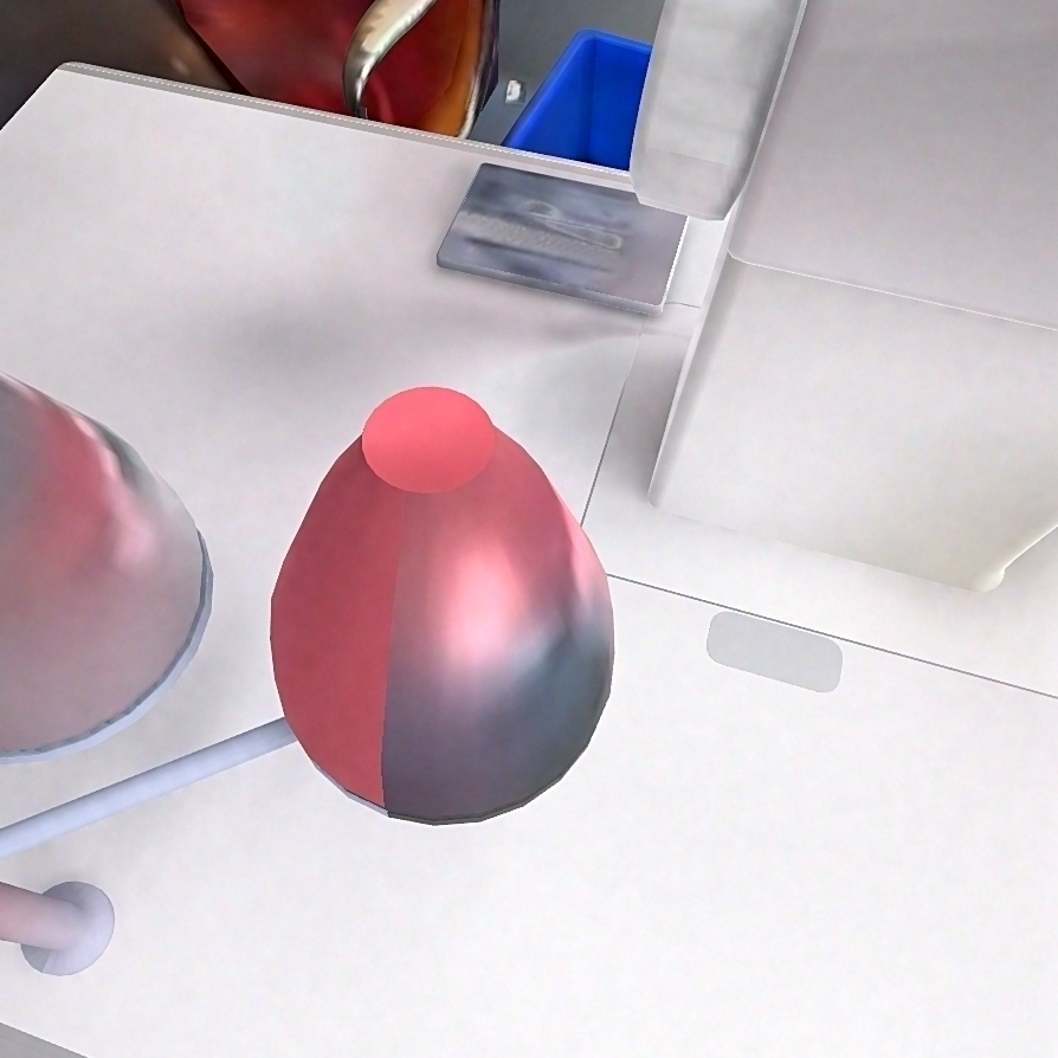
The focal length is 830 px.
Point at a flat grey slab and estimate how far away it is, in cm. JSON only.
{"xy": [630, 239], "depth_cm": 45.7}
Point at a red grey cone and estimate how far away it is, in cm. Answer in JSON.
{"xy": [485, 647], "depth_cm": 16.3}
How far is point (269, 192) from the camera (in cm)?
48.8
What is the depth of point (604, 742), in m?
0.34
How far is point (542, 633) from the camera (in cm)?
17.0
